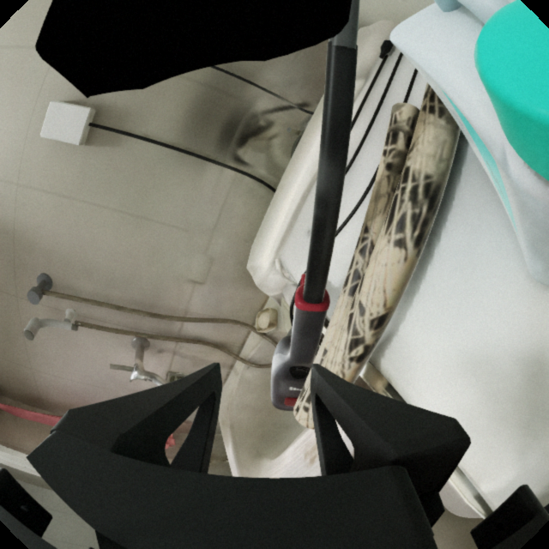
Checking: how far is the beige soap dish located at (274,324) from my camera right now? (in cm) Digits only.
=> 65.0
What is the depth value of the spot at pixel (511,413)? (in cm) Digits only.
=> 12.2
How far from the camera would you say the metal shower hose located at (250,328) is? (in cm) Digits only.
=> 69.1
